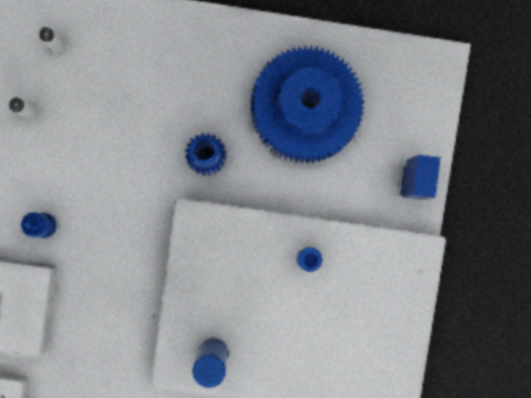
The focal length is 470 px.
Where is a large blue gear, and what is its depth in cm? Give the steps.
Position in the image: (279, 77)
Endpoints: (307, 49), (307, 162)
Size in the image = 162 − 49 = 113 px
True size ≈ 6.1 cm
Depth = focal length × true size ÷ size in the image = 470 × 6.1 ÷ 113 = 25.4 cm
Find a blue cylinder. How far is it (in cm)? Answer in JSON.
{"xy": [207, 370], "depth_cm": 22.4}
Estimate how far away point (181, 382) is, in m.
0.26
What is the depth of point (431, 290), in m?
0.26
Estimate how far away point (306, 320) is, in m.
0.26
